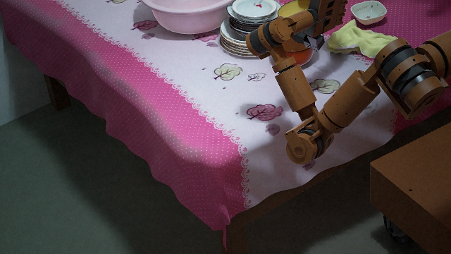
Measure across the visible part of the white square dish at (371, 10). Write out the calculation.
Physical size: about 10.7 cm
Edge pixels: (354, 16), (385, 8)
Apparent size = sqrt((385 - 354)^2 + (16 - 8)^2) = 32 px
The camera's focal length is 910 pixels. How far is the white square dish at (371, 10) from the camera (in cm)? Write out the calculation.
Distance from the camera = focal length * physical size / apparent size = 910 * 10.7 / 32 = 304.3 cm
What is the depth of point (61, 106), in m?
3.582
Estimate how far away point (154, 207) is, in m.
3.094
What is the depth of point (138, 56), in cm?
282.4
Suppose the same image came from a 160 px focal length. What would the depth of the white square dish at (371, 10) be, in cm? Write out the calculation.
Distance from the camera = focal length * physical size / apparent size = 160 * 10.7 / 32 = 53.5 cm
